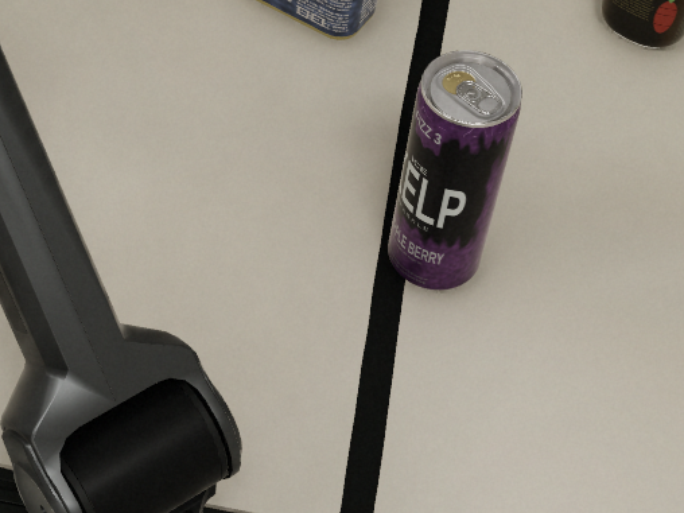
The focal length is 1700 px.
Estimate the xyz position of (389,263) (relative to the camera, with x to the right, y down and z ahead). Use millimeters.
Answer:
(29, 4, 1036)

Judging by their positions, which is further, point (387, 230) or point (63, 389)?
point (387, 230)

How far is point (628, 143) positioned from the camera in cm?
111.2

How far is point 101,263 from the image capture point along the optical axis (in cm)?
101.6

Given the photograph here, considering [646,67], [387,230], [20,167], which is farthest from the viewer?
[646,67]

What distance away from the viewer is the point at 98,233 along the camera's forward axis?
1.029m

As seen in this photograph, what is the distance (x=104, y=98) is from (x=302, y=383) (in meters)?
0.246

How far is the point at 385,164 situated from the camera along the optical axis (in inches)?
42.62

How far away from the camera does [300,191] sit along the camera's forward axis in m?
1.063

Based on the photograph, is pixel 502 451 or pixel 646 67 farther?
pixel 646 67

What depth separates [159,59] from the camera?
111.9cm

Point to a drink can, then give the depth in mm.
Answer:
(449, 183), 943 mm

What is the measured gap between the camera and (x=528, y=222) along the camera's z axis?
3.495 feet

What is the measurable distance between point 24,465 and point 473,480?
10.96 inches

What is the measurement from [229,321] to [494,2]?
32.7 cm

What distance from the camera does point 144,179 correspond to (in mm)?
1057

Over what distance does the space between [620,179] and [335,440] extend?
27.0 centimetres

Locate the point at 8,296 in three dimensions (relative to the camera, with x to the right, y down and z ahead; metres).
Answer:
(-0.153, 0.019, 0.776)
